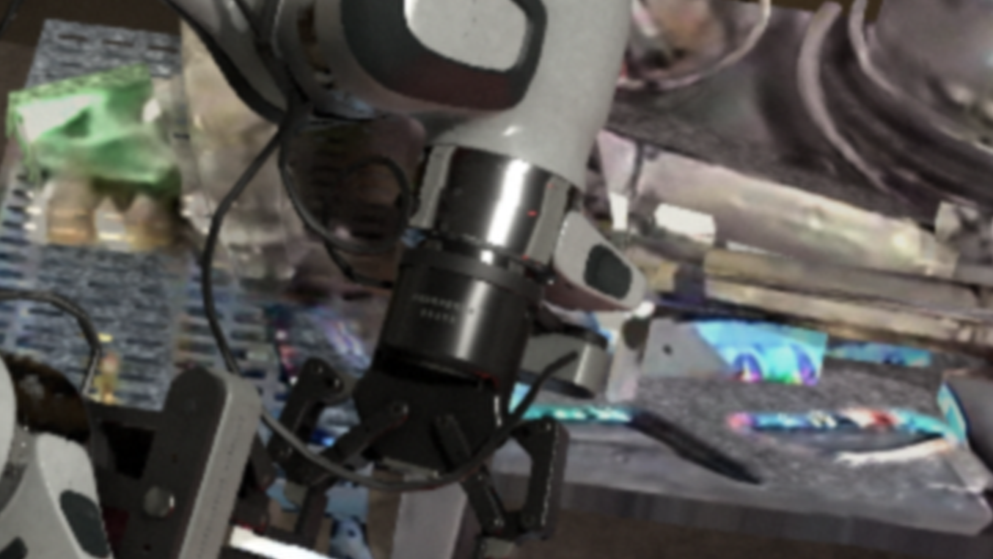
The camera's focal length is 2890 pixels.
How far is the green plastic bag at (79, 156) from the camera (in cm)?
217.3
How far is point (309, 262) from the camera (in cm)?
207.1
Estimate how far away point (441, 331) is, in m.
1.456
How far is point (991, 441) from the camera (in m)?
1.927
